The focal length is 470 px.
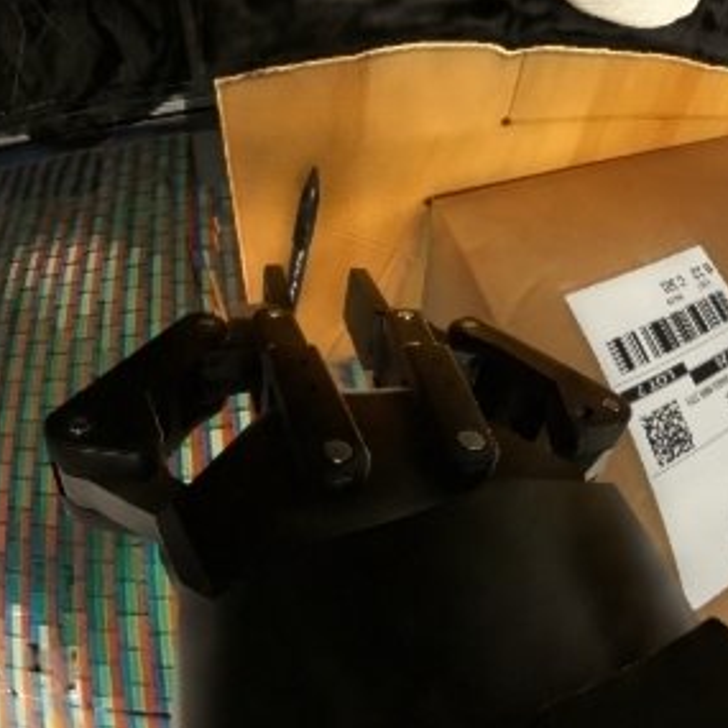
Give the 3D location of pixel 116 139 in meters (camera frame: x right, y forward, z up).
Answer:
(-0.543, 0.857, 0.492)

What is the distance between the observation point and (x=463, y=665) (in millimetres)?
36

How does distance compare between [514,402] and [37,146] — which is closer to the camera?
[514,402]

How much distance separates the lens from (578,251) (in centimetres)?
22.4

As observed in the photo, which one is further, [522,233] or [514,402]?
[522,233]

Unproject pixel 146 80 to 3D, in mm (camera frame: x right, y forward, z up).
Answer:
(-484, 859, 648)

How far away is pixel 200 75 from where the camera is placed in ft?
0.483

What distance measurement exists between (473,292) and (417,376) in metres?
0.132

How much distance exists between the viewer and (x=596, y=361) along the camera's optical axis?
197 mm

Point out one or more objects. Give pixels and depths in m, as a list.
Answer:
- pen (292, 277): 0.261 m

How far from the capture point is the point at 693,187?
0.794 feet

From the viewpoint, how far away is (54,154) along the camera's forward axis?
0.820 meters

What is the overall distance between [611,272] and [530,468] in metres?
0.168

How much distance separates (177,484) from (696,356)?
224mm

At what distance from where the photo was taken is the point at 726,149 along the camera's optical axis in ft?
0.848

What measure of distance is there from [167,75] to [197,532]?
1118 millimetres

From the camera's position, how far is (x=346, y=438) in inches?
3.26

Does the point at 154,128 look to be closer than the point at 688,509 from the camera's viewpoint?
No
